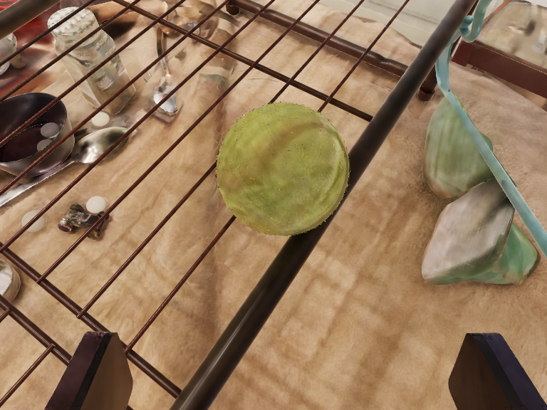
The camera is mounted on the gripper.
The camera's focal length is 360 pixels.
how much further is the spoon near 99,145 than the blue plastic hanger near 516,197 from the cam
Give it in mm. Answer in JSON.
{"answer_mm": 169}
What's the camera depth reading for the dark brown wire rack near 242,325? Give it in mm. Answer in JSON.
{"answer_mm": 166}
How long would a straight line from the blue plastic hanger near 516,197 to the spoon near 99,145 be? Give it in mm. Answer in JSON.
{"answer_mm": 371}
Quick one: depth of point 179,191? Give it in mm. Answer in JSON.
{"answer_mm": 345}
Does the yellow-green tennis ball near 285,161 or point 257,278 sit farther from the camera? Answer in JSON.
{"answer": "point 257,278"}
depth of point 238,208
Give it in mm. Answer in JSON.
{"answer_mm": 162}
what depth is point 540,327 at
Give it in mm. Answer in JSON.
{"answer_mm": 304}
